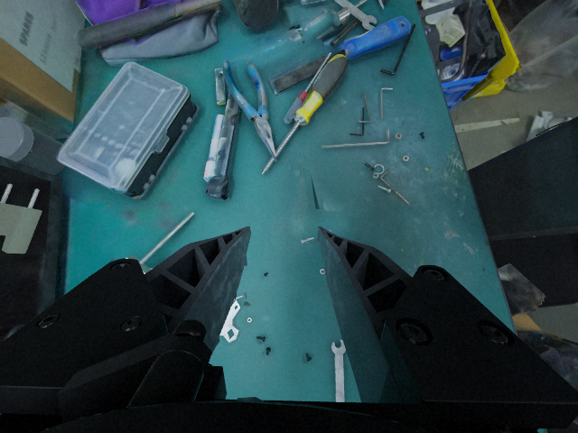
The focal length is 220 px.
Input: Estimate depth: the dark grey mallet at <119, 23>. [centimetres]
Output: Somewhere near 31.6 centimetres.
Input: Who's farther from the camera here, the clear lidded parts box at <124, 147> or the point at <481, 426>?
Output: The clear lidded parts box at <124, 147>, by depth.
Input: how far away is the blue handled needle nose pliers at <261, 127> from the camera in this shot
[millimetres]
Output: 306 millimetres, roughly.
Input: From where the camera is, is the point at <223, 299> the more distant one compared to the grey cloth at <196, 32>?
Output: No
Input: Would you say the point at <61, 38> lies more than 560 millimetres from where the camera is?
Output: No
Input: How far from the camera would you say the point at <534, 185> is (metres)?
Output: 0.284 metres from the camera.
